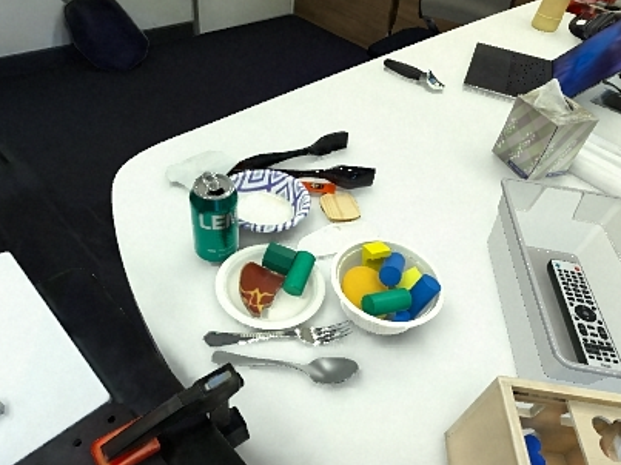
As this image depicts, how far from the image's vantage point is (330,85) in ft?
3.597

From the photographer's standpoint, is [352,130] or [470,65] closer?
[352,130]

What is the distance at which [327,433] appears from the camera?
47.3cm

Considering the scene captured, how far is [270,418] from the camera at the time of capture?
1.567 feet

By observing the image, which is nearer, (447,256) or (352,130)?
(447,256)

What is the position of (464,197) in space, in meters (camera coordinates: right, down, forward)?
(0.290, -0.064, 0.827)

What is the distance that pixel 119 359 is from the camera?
1.155 feet

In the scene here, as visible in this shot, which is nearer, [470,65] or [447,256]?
[447,256]

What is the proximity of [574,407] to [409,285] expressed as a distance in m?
0.244

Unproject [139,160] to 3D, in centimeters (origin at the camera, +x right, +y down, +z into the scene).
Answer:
(-31.3, -12.8, 78.3)

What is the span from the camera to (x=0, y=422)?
0.977ft

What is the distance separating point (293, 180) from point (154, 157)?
27.1 cm

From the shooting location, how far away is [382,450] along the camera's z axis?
1.536 feet

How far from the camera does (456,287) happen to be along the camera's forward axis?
65.9 centimetres

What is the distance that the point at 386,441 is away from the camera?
47.6cm

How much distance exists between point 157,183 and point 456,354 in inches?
21.64

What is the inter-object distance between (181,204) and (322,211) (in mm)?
239

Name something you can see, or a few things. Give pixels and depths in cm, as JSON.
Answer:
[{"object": "wooden shape sorter", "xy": [572, 450], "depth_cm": 46.5}]
